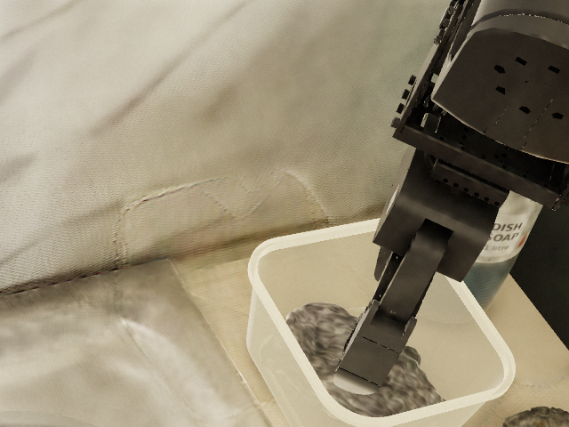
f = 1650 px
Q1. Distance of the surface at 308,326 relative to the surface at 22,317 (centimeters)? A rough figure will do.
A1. Around 18 cm

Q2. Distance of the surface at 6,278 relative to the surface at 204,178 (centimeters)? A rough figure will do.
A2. Around 13 cm

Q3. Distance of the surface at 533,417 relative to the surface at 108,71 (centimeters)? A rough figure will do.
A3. Around 35 cm

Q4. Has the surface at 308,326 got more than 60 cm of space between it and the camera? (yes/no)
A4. Yes

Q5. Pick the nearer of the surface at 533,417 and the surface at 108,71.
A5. The surface at 108,71

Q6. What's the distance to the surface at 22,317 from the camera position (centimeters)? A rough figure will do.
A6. Around 98 cm

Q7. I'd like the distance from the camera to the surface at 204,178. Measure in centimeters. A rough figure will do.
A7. Around 100 cm

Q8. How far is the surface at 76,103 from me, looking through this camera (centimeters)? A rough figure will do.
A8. Around 89 cm

